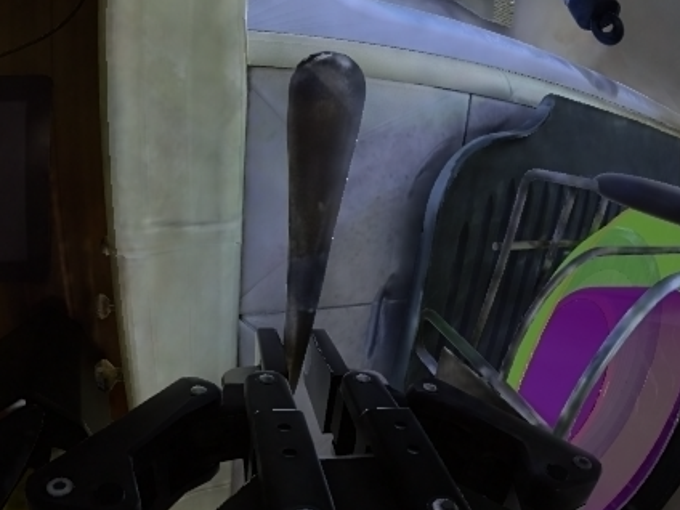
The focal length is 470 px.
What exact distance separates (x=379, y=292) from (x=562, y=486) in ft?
0.519

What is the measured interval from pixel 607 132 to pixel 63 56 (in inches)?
39.77

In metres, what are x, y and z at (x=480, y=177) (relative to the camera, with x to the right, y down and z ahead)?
(0.066, -0.037, 0.216)

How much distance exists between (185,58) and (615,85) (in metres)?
0.298

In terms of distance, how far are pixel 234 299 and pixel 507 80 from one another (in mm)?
186

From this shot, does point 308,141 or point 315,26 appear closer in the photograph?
point 308,141

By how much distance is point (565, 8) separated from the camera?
43.6 cm

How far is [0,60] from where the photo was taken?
2.539 feet

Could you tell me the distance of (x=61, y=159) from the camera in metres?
0.920

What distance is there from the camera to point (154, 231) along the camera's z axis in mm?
171

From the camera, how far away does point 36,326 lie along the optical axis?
89.4 centimetres

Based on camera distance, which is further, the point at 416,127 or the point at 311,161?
the point at 416,127

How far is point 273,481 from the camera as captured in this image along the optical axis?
7.5cm

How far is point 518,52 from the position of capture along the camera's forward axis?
0.249 m

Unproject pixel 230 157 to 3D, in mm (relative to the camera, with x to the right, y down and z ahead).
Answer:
(-42, -38, 179)

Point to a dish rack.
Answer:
[509,246]

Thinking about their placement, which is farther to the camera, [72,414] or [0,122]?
[0,122]

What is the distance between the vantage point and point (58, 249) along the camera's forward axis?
0.989 meters
